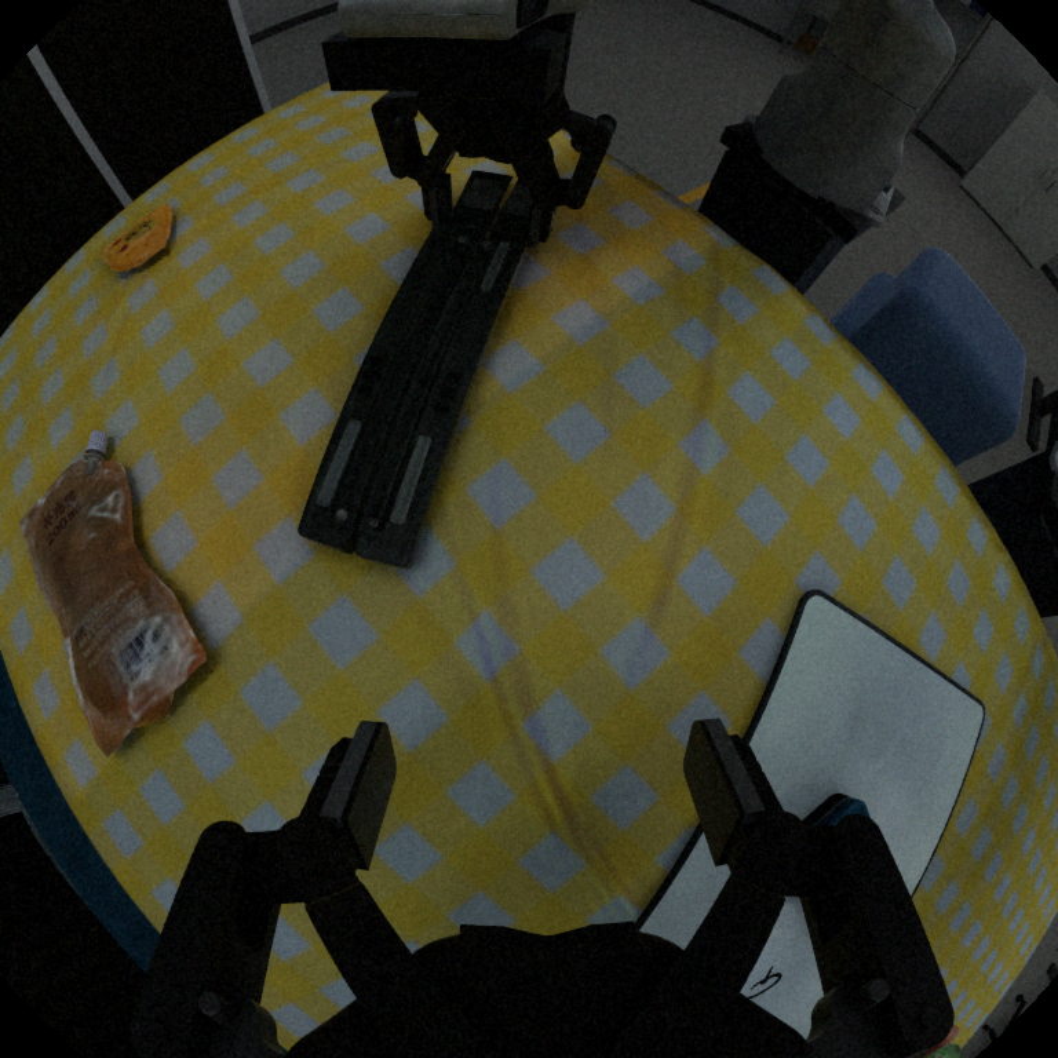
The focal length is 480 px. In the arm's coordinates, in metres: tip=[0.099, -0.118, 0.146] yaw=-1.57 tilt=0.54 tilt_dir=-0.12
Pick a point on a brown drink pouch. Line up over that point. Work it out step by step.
Brown drink pouch: at (131, 656)
Where the gripper would land: (521, 696)
Error right in the picture ~ -0.206 m
Error up in the picture ~ 0.005 m
Picture right, in the arm's axes = (cos(yaw), sin(yaw)) = (cos(-1.57), sin(-1.57)) = (0.001, -1.000)
Picture up, in the arm's axes = (-sin(yaw), cos(yaw)) = (1.000, 0.001)
Move = error right * picture right + error up * picture up = -0.206 * (0.001, -1.000) + 0.005 * (1.000, 0.001) = (0.005, 0.206) m
Goal = tip + move = (0.099, -0.118) + (0.005, 0.206) = (0.104, 0.088) m
Length of the move = sqrt(0.005**2 + 0.206**2) = 0.206 m
Lined up to begin with (within 0.02 m)? 0.206 >= 0.02, so no
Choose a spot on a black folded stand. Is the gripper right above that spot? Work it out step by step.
Black folded stand: at (402, 367)
Where the gripper would land: (521, 696)
Error right in the picture ~ -0.067 m
Error up in the picture ~ 0.170 m
Picture right, in the arm's axes = (cos(yaw), sin(yaw)) = (cos(-1.57), sin(-1.57)) = (0.001, -1.000)
Picture up, in the arm's axes = (-sin(yaw), cos(yaw)) = (1.000, 0.001)
Move = error right * picture right + error up * picture up = -0.067 * (0.001, -1.000) + 0.170 * (1.000, 0.001) = (0.170, 0.067) m
Goal = tip + move = (0.099, -0.118) + (0.170, 0.067) = (0.269, -0.051) m
Length of the move = sqrt(0.170**2 + 0.067**2) = 0.183 m
Lined up (within 0.02 m)? 0.183 >= 0.02, so no
